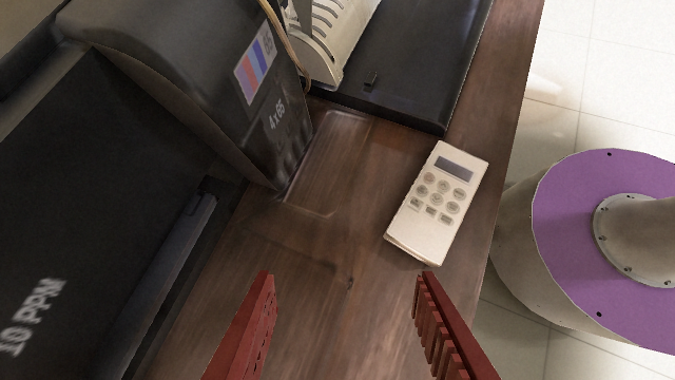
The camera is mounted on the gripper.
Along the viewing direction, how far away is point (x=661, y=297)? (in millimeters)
598 mm
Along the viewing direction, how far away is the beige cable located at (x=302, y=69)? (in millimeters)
167 mm
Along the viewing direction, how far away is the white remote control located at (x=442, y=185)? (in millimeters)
217 mm
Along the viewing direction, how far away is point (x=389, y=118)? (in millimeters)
261 mm
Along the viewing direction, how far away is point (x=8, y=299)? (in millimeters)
102 mm
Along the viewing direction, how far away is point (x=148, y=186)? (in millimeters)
144 mm
